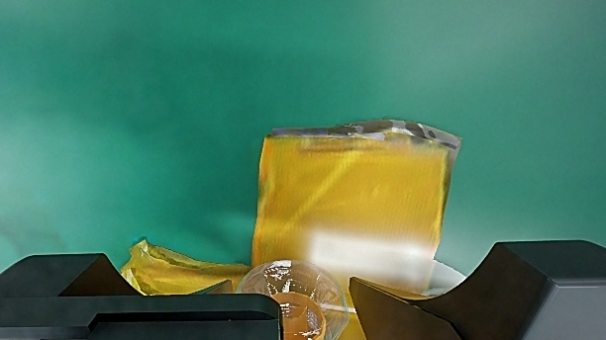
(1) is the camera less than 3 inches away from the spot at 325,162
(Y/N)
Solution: N.
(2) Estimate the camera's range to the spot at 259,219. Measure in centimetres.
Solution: About 16.3 centimetres.
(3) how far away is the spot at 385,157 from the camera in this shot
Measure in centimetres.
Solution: About 15.8 centimetres.
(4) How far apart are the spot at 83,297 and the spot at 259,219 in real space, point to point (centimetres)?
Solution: About 13.0 centimetres.
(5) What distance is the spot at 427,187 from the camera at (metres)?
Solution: About 0.163 metres.
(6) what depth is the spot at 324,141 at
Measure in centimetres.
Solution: About 15.5 centimetres.
